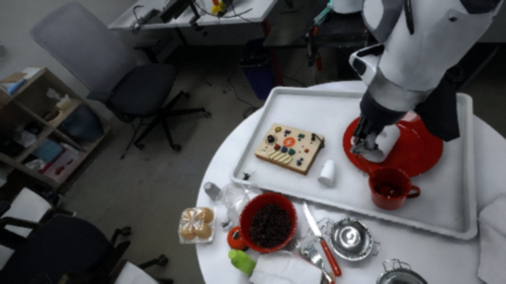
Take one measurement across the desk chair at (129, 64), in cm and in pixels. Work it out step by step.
Actual size ≈ 67.9 cm
Edge pixels: (94, 100), (155, 39)
Apparent size = √((155 - 94)² + (100 - 39)²) = 86 px
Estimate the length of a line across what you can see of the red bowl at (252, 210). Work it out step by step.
Actual size ≈ 16.2 cm
Edge pixels: (246, 244), (289, 201)
Apparent size = √((289 - 246)² + (244 - 201)²) = 61 px
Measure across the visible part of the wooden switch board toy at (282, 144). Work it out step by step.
Actual size ≈ 19.5 cm
Edge pixels: (264, 137), (316, 157)
Apparent size = √((316 - 264)² + (157 - 137)²) = 56 px
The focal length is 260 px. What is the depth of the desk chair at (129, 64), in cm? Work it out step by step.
Distance = focal length · actual size / apparent size = 260 · 67.9 / 86 = 205.3 cm
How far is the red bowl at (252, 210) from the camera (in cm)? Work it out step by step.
Distance = focal length · actual size / apparent size = 260 · 16.2 / 61 = 69.0 cm
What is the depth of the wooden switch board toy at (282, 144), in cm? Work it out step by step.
Distance = focal length · actual size / apparent size = 260 · 19.5 / 56 = 90.5 cm
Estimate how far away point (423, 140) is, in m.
0.730
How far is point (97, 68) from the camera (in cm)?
189.8
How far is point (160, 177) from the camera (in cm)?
202.8
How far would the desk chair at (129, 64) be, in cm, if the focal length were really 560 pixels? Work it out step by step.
Distance = focal length · actual size / apparent size = 560 · 67.9 / 86 = 442.1 cm
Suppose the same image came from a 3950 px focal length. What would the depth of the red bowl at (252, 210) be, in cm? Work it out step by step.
Distance = focal length · actual size / apparent size = 3950 · 16.2 / 61 = 1049.0 cm
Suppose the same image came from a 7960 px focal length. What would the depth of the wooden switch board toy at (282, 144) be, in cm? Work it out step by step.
Distance = focal length · actual size / apparent size = 7960 · 19.5 / 56 = 2771.8 cm
